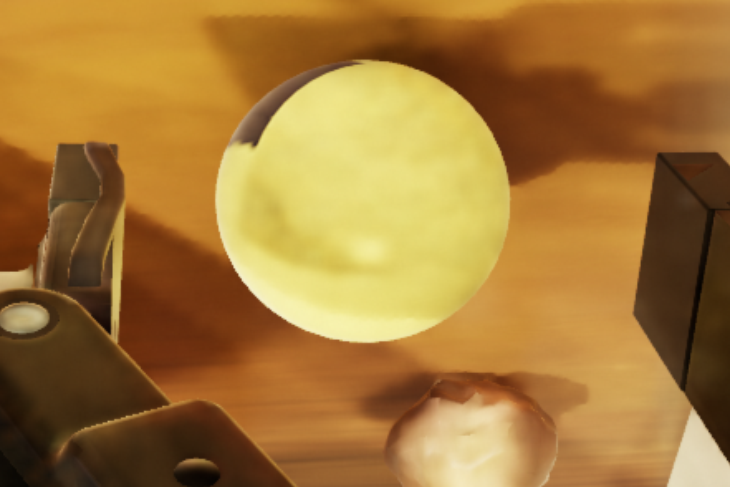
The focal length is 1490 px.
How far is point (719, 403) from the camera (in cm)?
15.0
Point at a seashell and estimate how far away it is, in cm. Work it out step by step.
Position in the image: (465, 424)
Endpoints: (395, 422), (551, 470)
Apparent size = sqrt((551 - 395)^2 + (470 - 422)^2) = 163 px
Physical size ≈ 3.4 cm
Distance = focal length * physical size / apparent size = 1490 * 3.4 / 163 = 31.1 cm
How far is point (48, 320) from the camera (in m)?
0.12
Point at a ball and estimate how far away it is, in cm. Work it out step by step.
Position in the image: (361, 168)
Endpoints: (215, 201), (509, 201)
Apparent size = 509 - 215 = 294 px
Physical size ≈ 3.7 cm
Distance = focal length * physical size / apparent size = 1490 * 3.7 / 294 = 18.8 cm
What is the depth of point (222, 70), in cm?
20.7
